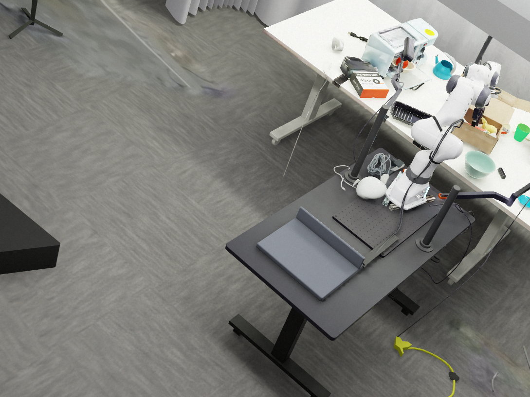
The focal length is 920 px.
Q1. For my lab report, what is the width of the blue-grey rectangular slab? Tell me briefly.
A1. Best guess: 1.2 feet.

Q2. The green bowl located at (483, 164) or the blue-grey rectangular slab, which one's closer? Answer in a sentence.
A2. The blue-grey rectangular slab sits closer.

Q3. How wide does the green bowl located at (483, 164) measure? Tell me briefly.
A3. Roughly 0.5 feet.

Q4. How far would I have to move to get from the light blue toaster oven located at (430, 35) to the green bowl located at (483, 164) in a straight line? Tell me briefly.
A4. roughly 3.0 feet

